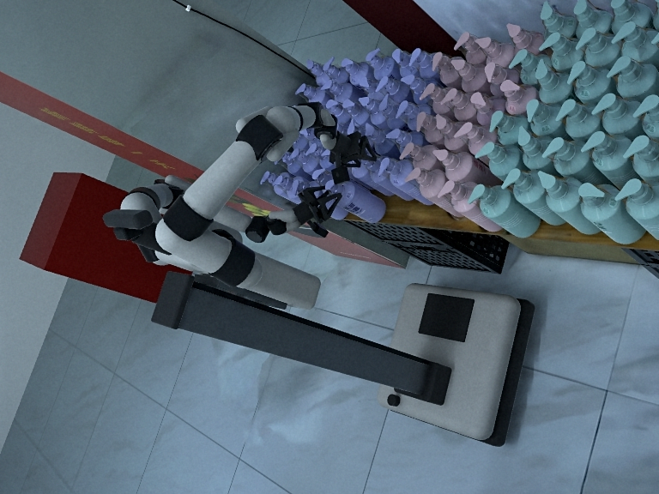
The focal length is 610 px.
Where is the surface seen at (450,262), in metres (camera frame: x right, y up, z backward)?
(0.465, -0.061, -2.357)

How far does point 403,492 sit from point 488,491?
0.354 meters

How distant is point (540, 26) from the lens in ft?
6.202

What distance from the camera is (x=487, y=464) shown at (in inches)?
80.67

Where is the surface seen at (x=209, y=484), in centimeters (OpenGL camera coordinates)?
(-59.9, -118.7, -305.5)

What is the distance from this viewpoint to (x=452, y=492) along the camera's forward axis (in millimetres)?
2106

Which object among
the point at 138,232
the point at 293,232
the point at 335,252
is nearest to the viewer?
the point at 138,232

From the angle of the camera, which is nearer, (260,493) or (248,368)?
(260,493)

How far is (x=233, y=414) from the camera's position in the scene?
10.170ft

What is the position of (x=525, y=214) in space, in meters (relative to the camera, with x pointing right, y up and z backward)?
(0.462, 0.076, -1.440)

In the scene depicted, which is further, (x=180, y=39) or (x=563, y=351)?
(x=563, y=351)

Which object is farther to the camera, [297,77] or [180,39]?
[297,77]

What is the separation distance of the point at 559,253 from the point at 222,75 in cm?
125.5

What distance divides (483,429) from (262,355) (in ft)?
4.717

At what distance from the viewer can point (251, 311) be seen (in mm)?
1522

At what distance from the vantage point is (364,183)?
1921 mm

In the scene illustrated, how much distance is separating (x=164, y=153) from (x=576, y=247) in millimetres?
1321

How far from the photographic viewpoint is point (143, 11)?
1.746 meters

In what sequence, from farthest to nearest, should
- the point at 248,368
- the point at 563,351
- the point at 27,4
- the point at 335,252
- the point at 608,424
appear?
the point at 248,368, the point at 335,252, the point at 563,351, the point at 608,424, the point at 27,4

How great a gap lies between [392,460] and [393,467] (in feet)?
0.092

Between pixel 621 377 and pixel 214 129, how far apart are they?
57.70 inches

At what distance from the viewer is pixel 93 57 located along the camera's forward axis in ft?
5.496

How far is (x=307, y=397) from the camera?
2.762 meters
